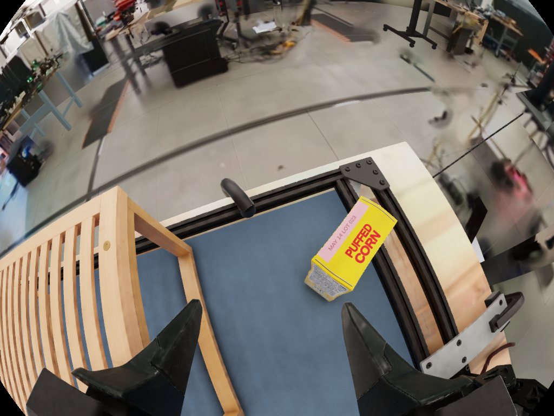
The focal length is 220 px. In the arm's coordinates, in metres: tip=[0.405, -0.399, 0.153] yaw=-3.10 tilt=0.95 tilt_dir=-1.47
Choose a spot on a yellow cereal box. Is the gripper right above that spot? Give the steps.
Yellow cereal box: at (353, 258)
Spot straight below the gripper: (285, 312)
Gap right in the picture ≈ 0.058 m
Gap up in the picture ≈ 0.038 m
Picture right, in the arm's axes = (cos(yaw), sin(yaw)) = (cos(-3.10), sin(-3.10)) = (-0.999, -0.042)
Picture up, in the arm's axes = (-sin(yaw), cos(yaw)) = (0.042, -0.999)
Move = gap right × picture right + gap up × picture up = 0.058 × (-0.999, -0.042) + 0.038 × (0.042, -0.999) = (-0.056, -0.040) m
New position = tip + move = (0.405, -0.399) + (-0.056, -0.040) = (0.349, -0.439) m
Distance to move = √((-0.056)² + (-0.040)²) = 0.069 m
Lined up (within 0.02 m)? 0.069 ≥ 0.02, so no
